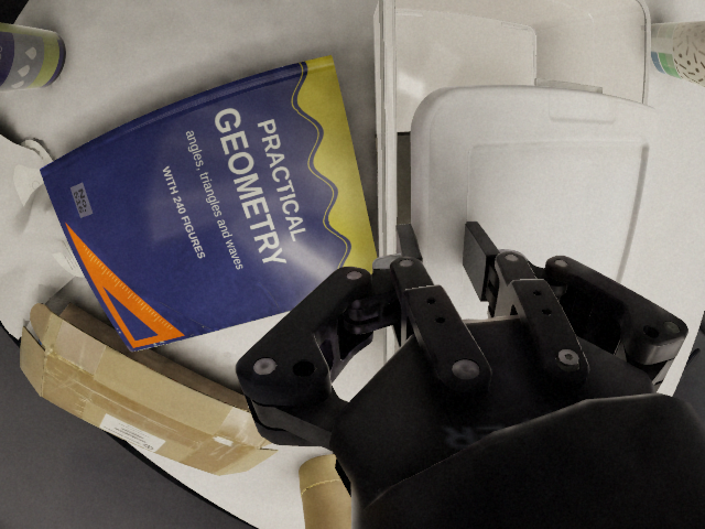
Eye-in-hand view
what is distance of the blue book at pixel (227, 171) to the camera ~23 centimeters
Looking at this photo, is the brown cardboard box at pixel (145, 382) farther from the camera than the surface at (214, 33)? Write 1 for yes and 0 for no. 1
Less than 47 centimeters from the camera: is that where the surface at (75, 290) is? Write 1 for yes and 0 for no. 1
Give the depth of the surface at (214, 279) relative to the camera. ~27 centimeters
